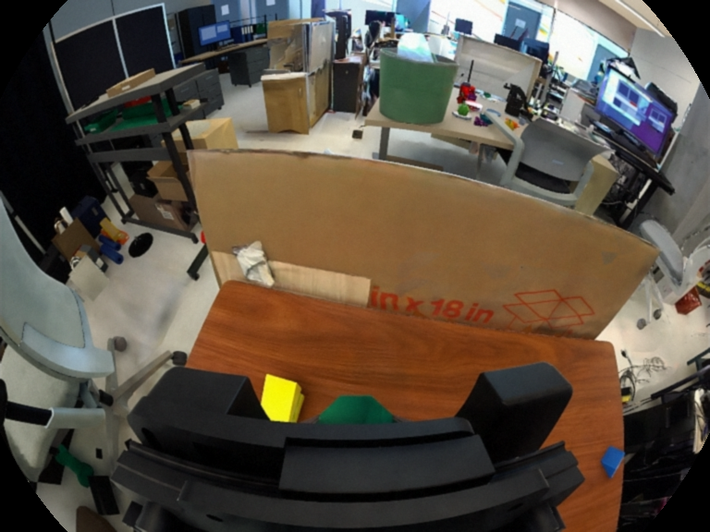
Is the distance from the camera to the crumpled white wrapper at <254, 259> greater than the distance to the green bin at <412, 88>? Write 1 for yes and 0 for no. -> 0
Looking at this photo, what's the depth of the large cardboard box at <506, 284>? -> 276 mm
Estimate the distance between the camera and the light grey chair at <652, 237>. -> 915 mm
Which has the lower depth value, the spot at pixel <351, 317> or the spot at pixel <120, 99>? -> the spot at pixel <351, 317>
Let me know whether the spot at pixel <256, 322> is farther from the camera than 160 mm. Write 1 for yes and 0 for no. -> 1
How far back is the spot at pixel <527, 198> relative to the spot at pixel <490, 530>, as seen by the camera? -> 185 mm
Next, the distance between the light grey chair at <652, 237> and the large cardboard box at <506, 284>. -> 1769 mm
